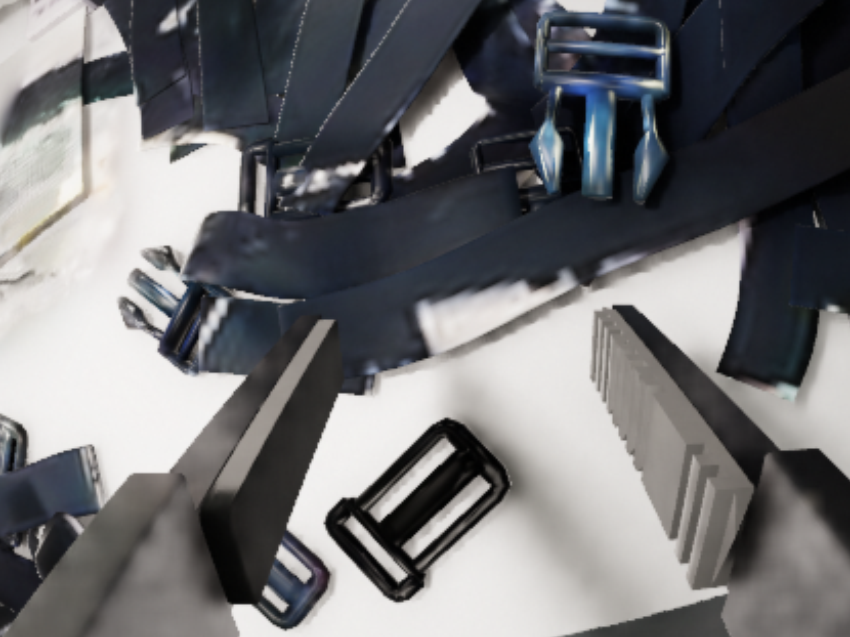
the black plastic buckle at pixel (402, 517) physical width: 1 inch
more distant: the pronged buckle at pixel (646, 171) or the strap at pixel (11, 508): The strap
